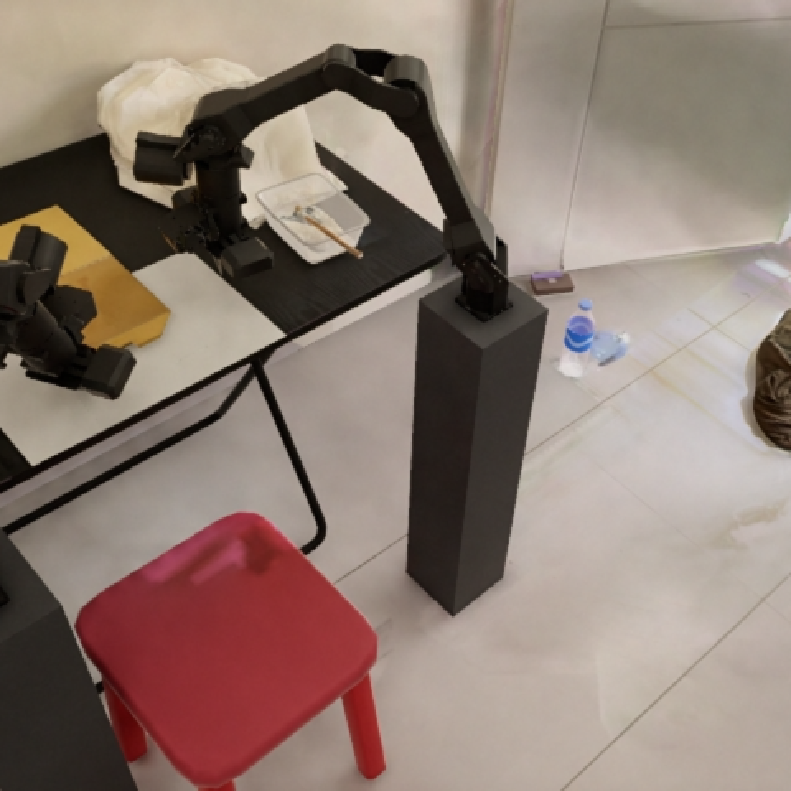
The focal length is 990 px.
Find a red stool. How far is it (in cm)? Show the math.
Position in the image: (248, 605)
Edges: (92, 662), (378, 639)
Span in pixels = sqrt((378 - 92)**2 + (662 - 639)**2) = 287 px
Real span ~ 38.9 cm
Depth = focal length * real span / span in pixels = 990 * 38.9 / 287 = 134.2 cm
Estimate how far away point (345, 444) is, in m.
2.24
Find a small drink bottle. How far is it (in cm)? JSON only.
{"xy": [585, 325], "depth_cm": 234.3}
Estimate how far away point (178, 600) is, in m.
1.43
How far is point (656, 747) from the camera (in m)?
1.81
